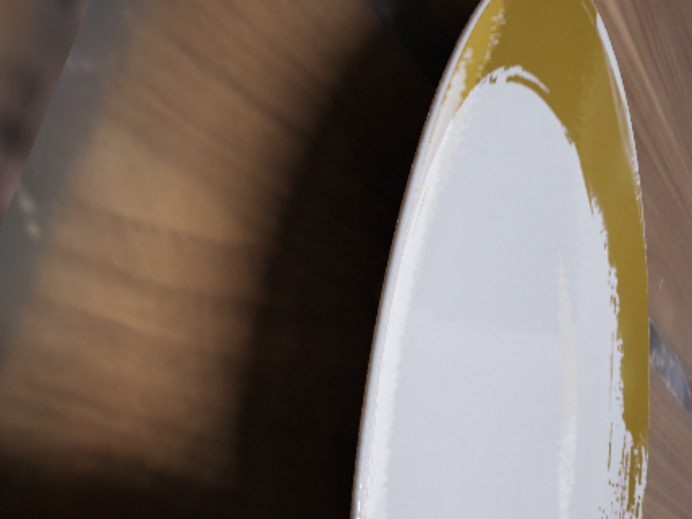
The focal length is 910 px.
Prompt: Nearer to camera: the point at (x=642, y=498), or the point at (x=85, y=138)?
[A] the point at (x=642, y=498)
[B] the point at (x=85, y=138)
Response: B

Prompt: what is distance of the point at (x=248, y=437) to the camera
[A] 176 millimeters
[B] 300 millimeters
Response: A

Prompt: how far away is the point at (x=480, y=17) from the camera in this shot
[A] 83 millimeters
[B] 179 millimeters
[C] 39 millimeters
Response: B

Prompt: Any idea how far the point at (x=248, y=437) is from the point at (x=85, y=138)?
[A] 67 millimeters
[B] 38 millimeters
[C] 22 millimeters
Response: A

Prompt: how far is the point at (x=324, y=412) from the point at (x=255, y=247) in real life
[A] 23 millimeters
[B] 44 millimeters
[C] 6 millimeters
[D] 12 millimeters
Response: B

